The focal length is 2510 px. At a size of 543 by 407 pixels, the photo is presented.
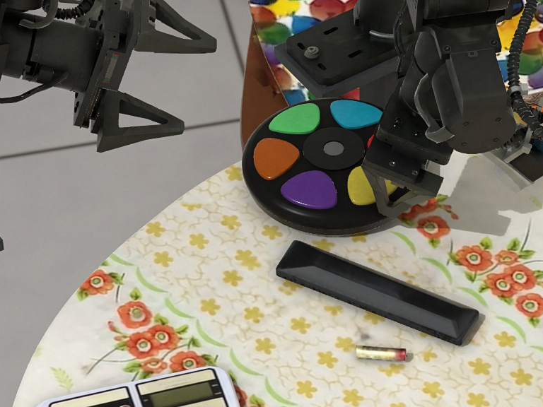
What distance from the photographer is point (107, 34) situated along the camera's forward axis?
213.3 cm

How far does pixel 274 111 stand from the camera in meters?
2.693

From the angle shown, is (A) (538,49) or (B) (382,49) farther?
(A) (538,49)

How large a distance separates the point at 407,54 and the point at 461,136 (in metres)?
0.118

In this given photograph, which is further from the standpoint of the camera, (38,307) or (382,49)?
(38,307)

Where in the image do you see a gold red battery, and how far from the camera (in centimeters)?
(368, 352), 206.5 centimeters

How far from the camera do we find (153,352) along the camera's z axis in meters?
2.082

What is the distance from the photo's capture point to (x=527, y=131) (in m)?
2.082

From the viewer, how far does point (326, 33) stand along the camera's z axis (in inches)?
92.41

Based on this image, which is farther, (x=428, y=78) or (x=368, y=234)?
(x=368, y=234)

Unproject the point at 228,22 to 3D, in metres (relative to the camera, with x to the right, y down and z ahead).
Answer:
(-0.058, -0.247, 3.437)

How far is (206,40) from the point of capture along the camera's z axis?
216.5 centimetres

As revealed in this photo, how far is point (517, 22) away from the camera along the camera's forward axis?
9.014 ft

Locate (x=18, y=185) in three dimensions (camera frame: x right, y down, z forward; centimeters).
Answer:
(-32.3, -2.3, 321.8)

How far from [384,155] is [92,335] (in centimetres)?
28.6

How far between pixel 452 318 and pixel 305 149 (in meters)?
0.224

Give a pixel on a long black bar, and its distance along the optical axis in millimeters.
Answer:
(461, 321), 2080 millimeters

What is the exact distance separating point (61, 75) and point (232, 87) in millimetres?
1204

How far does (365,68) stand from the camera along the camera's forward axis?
7.604 ft
